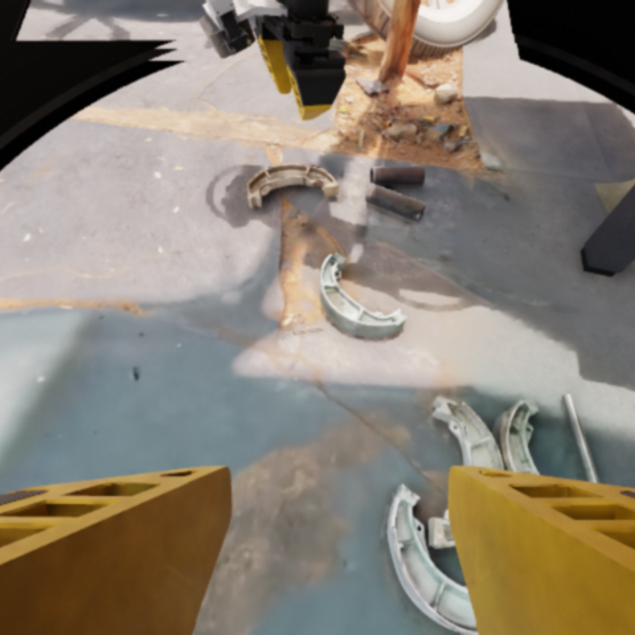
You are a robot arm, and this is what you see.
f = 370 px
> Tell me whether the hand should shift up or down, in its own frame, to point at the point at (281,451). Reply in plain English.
For pointing at the point at (281,451), the required vertical shift in the end effector's frame is down.
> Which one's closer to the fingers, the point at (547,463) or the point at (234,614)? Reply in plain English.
It would be the point at (234,614).
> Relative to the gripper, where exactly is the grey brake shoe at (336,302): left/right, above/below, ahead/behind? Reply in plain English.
The move is 0.7 in to the left, 0.4 in up and 12.9 in forward.
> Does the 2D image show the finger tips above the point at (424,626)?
Yes.
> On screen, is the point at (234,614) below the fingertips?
Yes.
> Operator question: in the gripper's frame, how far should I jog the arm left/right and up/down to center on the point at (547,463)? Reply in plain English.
Aligning the claw with the point at (547,463) in the gripper frame takes 7.3 in to the right and 5.3 in down.
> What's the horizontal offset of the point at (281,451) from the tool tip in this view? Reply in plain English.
2.5 in to the left to line up with the point at (281,451).
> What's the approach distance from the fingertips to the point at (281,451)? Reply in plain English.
Looks like 9.0 in.
